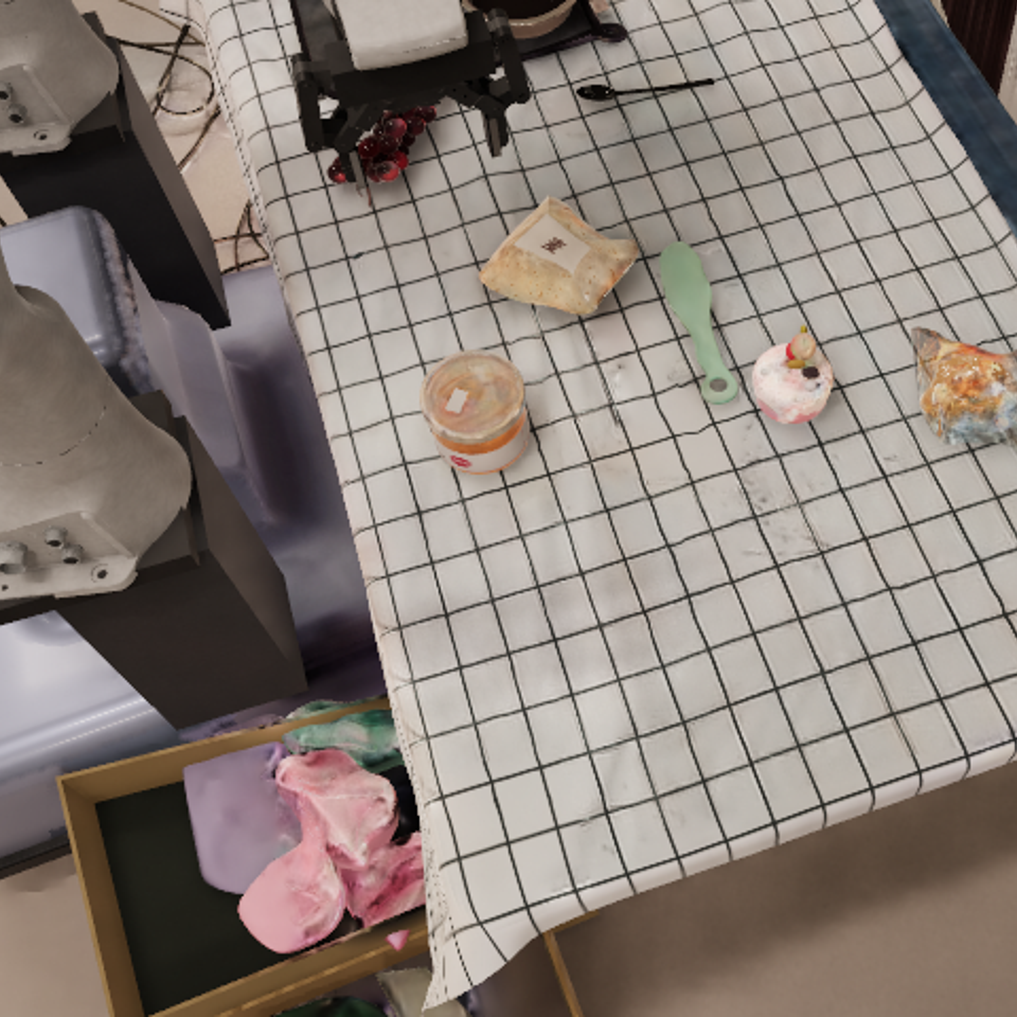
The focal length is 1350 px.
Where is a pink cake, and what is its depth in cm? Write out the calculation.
Location: (795, 390)
Edge pixels: (759, 406), (826, 359)
Size in pixels = √((826 - 759)² + (406 - 359)²) = 82 px
Real size ≈ 6.9 cm
Depth = focal length · real size / size in pixels = 1350 · 6.9 / 82 = 113.6 cm
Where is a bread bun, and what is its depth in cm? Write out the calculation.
Location: (975, 409)
Edge pixels: (971, 442), (985, 349)
Size in pixels = √((985 - 971)² + (442 - 349)²) = 94 px
Real size ≈ 7.8 cm
Depth = focal length · real size / size in pixels = 1350 · 7.8 / 94 = 112.0 cm
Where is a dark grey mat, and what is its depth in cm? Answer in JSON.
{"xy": [585, 11], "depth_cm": 139.6}
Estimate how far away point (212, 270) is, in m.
1.631
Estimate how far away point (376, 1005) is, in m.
1.356
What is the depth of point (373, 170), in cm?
128.4
